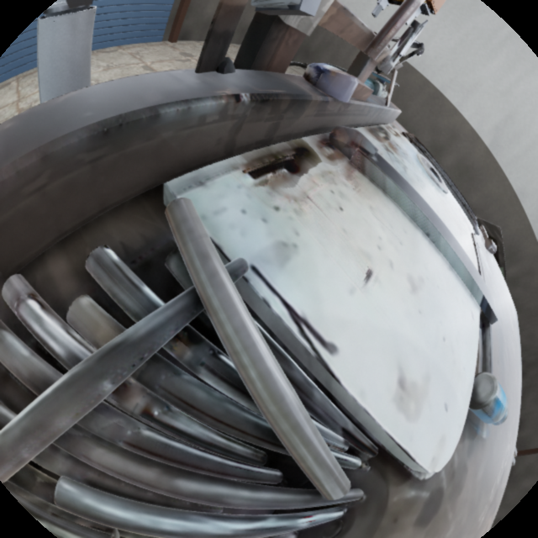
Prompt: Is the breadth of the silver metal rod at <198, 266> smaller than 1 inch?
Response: yes

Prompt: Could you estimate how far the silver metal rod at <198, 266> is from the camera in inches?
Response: 2.9

